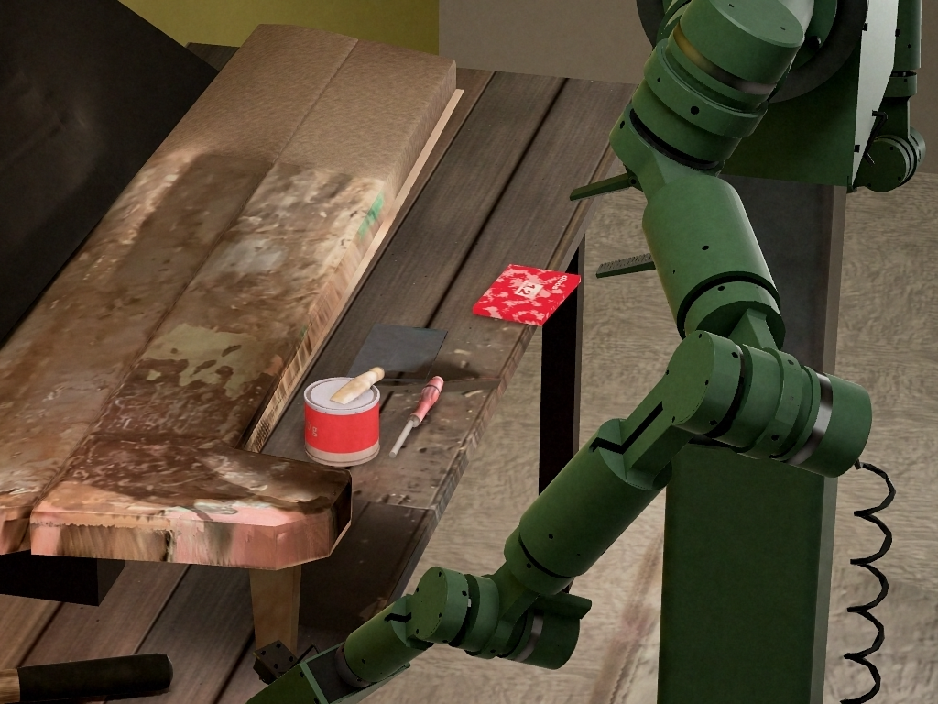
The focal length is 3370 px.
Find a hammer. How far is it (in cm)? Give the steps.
Position in the image: (141, 678)
Endpoints: (83, 660), (87, 697)
Size in the image = √((87 - 83)² + (697 - 660)²) = 37 px
True size ≈ 3.3 cm
Depth = focal length × true size / size in the image = 3370 × 3.3 / 37 = 300.6 cm
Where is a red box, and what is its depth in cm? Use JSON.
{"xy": [527, 297], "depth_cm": 375.1}
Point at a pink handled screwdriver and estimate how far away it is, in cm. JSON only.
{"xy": [416, 417], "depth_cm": 346.7}
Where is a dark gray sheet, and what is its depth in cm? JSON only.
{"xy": [391, 351], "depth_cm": 363.4}
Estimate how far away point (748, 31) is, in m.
2.489
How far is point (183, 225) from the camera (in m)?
3.531
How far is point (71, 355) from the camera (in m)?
3.257
